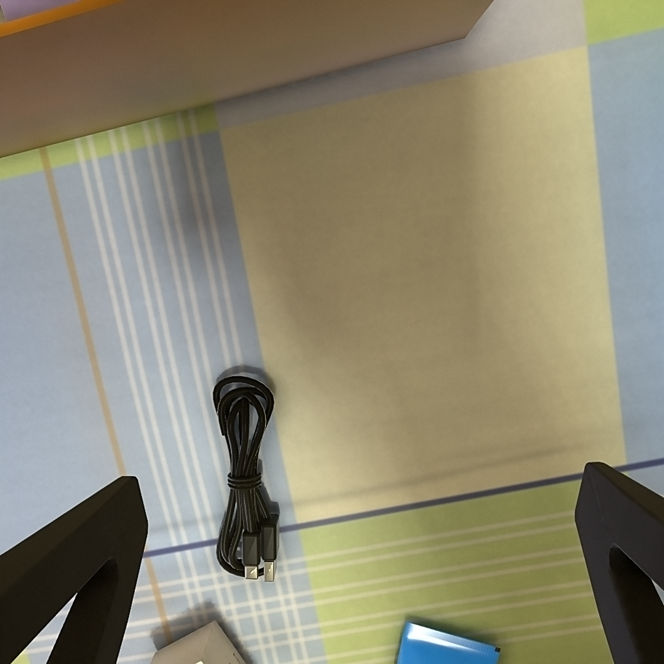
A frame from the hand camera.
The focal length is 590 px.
The surface at (x=153, y=69) has a depth from the camera of 0.173 m.
The surface at (x=115, y=557) appears at a camera distance of 0.101 m.
From where the picture was taken, the surface at (x=484, y=652) is about 0.275 m away.
The distance between the lens and the surface at (x=237, y=456) is 0.257 m.
In this image, the depth of the surface at (x=220, y=69) is roughly 0.192 m.
Measured in 3D, the distance from the surface at (x=220, y=69) to the surface at (x=441, y=43) is 0.092 m.
The 3D distance between the surface at (x=63, y=94) and the surface at (x=237, y=456) comes to 0.154 m.
